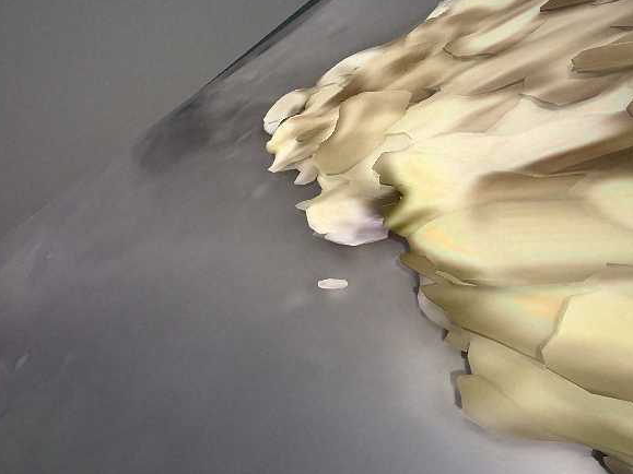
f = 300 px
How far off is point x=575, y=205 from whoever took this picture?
It's roughly 65 millimeters from the lens.
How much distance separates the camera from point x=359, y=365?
Depth: 71 millimeters.
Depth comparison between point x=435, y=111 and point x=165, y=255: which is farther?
Point x=165, y=255 is further away.
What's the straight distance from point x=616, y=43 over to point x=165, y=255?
Close to 167 millimeters.
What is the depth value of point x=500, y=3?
I'd estimate 112 millimeters.
